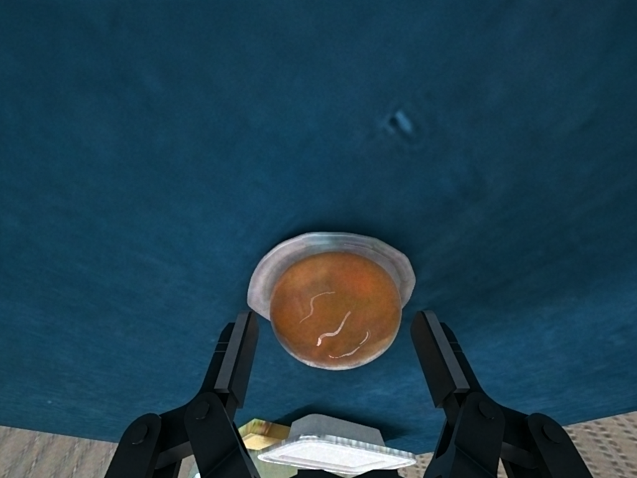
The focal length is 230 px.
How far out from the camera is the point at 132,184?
0.103 metres

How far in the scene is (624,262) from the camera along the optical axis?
130 mm

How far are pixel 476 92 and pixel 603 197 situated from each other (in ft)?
0.284

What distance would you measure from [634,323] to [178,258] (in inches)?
12.42

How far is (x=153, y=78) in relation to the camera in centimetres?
7.9

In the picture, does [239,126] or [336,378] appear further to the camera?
[336,378]

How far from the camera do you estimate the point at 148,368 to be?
0.212 meters

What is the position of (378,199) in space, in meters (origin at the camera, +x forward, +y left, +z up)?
(0.107, -0.028, 0.018)

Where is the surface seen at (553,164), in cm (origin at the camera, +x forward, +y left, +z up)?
(9.7, -10.0, 3.1)

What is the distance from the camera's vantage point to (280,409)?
27.7cm

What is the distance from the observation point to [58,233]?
0.119 meters

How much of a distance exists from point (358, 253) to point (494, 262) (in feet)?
0.269

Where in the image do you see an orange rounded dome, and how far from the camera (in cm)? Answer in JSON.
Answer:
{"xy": [344, 287], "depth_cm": 9.9}

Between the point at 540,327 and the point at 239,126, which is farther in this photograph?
the point at 540,327

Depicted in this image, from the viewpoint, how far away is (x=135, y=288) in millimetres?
145

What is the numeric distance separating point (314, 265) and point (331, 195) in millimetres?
34

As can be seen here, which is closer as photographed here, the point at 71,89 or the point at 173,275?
the point at 71,89

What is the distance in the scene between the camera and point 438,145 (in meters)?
0.092
